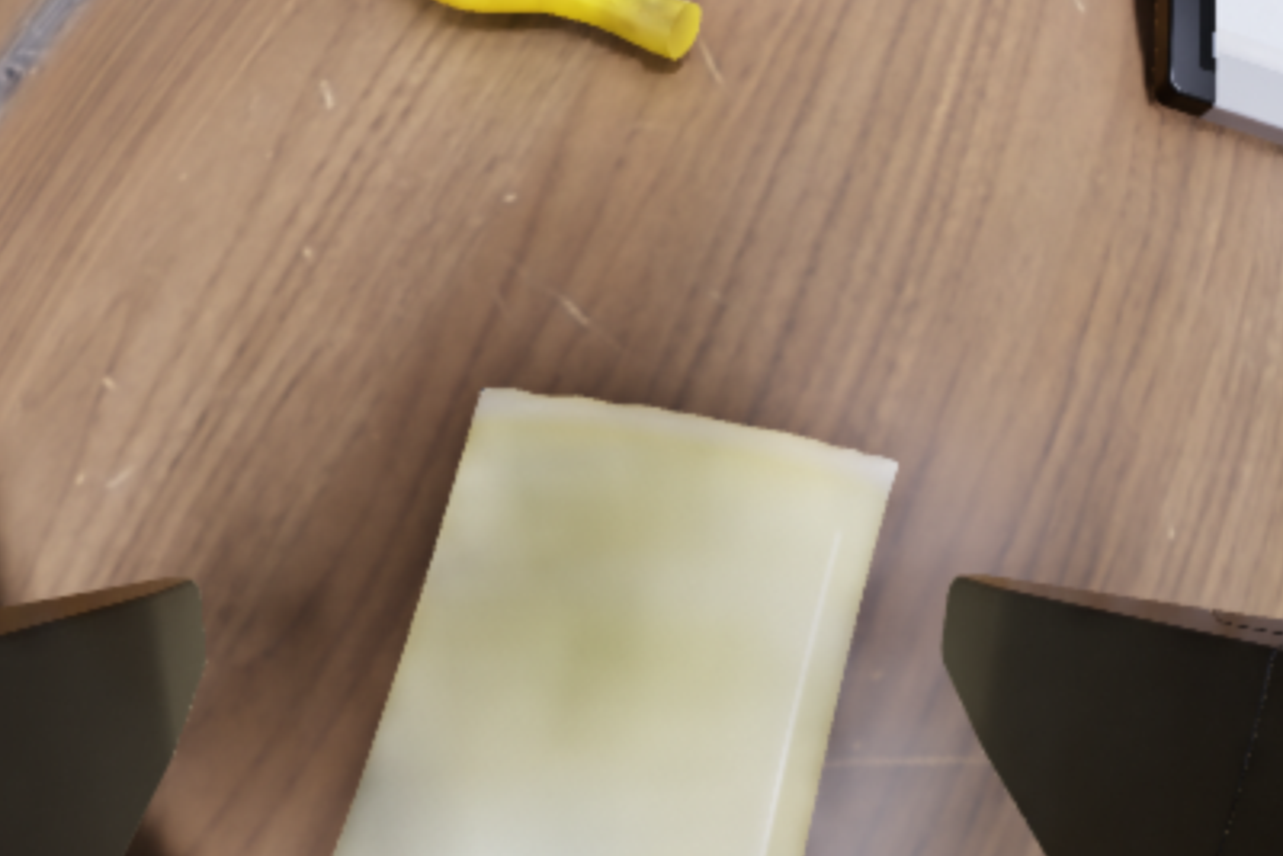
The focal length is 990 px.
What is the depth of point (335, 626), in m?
0.183
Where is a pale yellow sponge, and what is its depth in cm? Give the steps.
Location: (655, 549)
Edges: (401, 655), (824, 752)
Size in pixels = sqrt((824 - 401)^2 + (752 - 655)^2) = 434 px
Physical size ≈ 7.0 cm
Distance from the camera = focal length * physical size / size in pixels = 990 * 7.0 / 434 = 16.0 cm
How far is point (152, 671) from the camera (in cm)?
9.2
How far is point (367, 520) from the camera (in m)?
0.187
